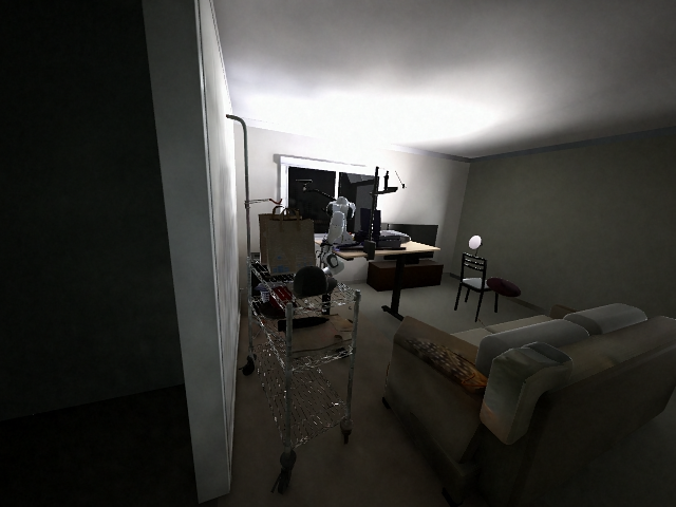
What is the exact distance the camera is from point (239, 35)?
141.0cm

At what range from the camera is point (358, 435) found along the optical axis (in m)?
1.470

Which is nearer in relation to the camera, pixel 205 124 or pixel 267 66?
pixel 205 124

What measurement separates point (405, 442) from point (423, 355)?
62.3 cm

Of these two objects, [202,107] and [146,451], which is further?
[146,451]

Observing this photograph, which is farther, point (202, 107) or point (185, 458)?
point (185, 458)

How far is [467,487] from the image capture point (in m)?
1.116

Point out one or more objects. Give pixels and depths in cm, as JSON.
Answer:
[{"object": "black cap", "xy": [305, 276], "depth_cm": 107.3}, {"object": "wire rack", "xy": [284, 477], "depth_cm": 113.9}, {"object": "brown paper bag", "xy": [290, 241], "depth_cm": 143.6}]

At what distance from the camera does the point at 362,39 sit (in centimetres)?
137.7

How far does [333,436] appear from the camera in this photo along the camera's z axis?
1.453 m

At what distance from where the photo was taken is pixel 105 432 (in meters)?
1.392

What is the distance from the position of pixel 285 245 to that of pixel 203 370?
2.473 feet

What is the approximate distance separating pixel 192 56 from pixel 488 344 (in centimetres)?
171.3

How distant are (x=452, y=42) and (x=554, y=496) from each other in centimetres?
262.3

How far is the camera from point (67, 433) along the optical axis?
54.04 inches

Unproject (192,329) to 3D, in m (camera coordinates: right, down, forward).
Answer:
(-0.579, 0.301, 0.901)

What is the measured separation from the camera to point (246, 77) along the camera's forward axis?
1916 mm

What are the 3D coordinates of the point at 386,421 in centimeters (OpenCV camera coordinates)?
(33.5, 117.4, 157.4)
